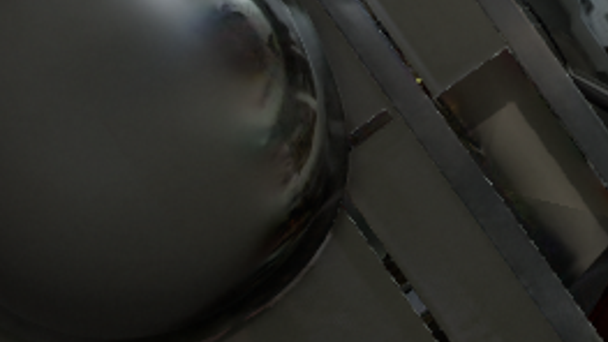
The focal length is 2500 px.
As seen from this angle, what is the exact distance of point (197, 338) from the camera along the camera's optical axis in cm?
196.9

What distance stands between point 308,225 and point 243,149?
0.098 metres

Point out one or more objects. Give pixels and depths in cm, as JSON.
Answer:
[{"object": "long metal rod", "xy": [604, 95], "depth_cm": 222.0}, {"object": "domed steel cover", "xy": [28, 114], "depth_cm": 189.5}]

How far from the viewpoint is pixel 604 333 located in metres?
2.134

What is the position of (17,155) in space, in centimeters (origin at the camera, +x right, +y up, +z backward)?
(-21.5, 1.2, -189.6)

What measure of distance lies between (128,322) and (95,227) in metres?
0.090

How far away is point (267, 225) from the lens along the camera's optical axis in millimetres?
1910

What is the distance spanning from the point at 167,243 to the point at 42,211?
0.097 meters

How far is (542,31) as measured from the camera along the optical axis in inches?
91.67

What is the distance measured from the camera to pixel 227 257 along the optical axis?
1.908 m

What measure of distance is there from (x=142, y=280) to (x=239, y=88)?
16.3 centimetres

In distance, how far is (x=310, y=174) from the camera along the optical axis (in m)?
1.926

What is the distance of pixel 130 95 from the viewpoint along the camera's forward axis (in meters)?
1.886

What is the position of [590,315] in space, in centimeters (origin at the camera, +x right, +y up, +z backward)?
(24.5, -12.4, -213.5)

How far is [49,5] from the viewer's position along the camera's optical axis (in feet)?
6.238
